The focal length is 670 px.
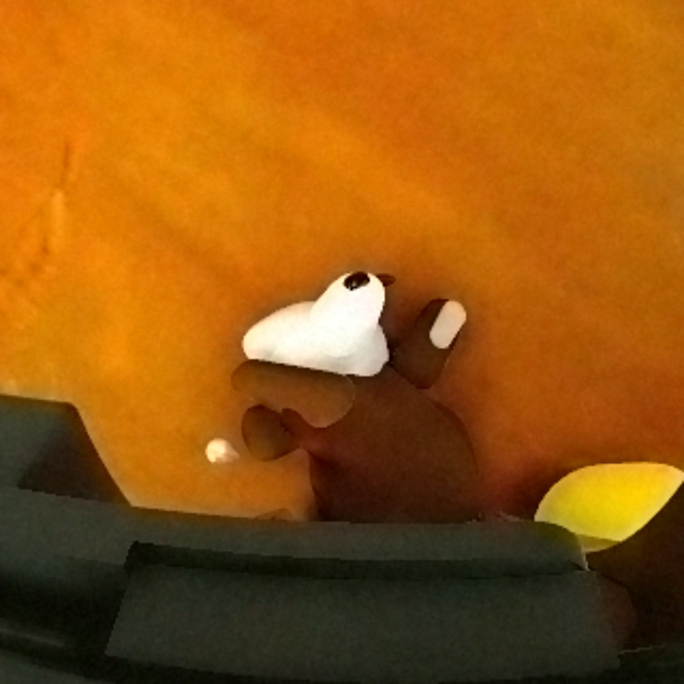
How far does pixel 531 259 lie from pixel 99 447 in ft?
0.406

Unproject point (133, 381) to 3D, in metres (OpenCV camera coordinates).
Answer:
(-0.055, 0.012, 0.171)

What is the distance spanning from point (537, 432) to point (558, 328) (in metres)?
0.026

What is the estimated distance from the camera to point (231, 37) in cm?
16.1

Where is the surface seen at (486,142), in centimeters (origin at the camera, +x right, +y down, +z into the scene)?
(3.6, -4.9, 15.5)

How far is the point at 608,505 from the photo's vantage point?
0.131m

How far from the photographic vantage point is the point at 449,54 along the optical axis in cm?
15.5

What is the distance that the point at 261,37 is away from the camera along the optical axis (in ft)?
0.527

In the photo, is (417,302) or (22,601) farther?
(417,302)

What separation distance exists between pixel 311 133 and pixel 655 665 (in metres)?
0.146

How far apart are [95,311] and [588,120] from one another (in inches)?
5.45

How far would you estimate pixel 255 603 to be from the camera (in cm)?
3.8

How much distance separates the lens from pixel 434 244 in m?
0.159

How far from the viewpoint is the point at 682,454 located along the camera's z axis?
0.155 meters

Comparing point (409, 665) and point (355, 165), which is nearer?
point (409, 665)

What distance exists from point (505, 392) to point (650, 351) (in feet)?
0.125

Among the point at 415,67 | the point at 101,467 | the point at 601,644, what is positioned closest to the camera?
the point at 601,644

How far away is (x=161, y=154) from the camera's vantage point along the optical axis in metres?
0.166

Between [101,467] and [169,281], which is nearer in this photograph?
[101,467]

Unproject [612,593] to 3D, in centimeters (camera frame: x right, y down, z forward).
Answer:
(3.2, 3.2, 7.3)

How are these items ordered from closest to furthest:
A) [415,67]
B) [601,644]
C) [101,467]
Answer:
[601,644] → [101,467] → [415,67]

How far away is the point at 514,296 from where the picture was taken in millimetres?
157

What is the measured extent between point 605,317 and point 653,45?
0.239 ft
